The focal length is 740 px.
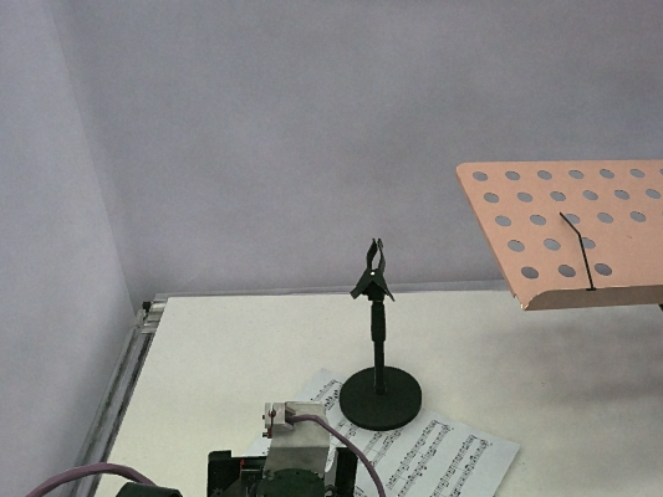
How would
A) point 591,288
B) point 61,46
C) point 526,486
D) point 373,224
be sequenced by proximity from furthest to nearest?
1. point 373,224
2. point 61,46
3. point 526,486
4. point 591,288

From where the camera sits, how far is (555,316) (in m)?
1.134

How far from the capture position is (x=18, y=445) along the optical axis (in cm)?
84.5

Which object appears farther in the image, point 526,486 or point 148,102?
point 148,102

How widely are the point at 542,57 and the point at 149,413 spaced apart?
0.727m

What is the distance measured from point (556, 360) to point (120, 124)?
28.21 inches

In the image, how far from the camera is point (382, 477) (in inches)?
35.51

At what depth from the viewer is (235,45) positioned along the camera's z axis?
102.0 cm

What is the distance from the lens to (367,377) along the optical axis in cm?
102.7

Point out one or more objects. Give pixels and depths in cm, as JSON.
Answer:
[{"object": "black microphone stand", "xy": [388, 396], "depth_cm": 99.0}]

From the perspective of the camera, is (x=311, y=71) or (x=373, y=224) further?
(x=373, y=224)

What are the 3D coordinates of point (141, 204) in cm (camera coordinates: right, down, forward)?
(-29.9, -6.9, 116.5)

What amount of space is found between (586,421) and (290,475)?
49.2 centimetres

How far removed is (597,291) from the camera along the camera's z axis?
0.742 metres

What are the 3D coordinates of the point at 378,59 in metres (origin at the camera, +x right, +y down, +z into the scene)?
(0.065, -0.262, 1.026)

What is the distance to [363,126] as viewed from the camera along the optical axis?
108.2cm

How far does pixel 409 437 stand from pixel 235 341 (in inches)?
12.79

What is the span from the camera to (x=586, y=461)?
35.62 inches
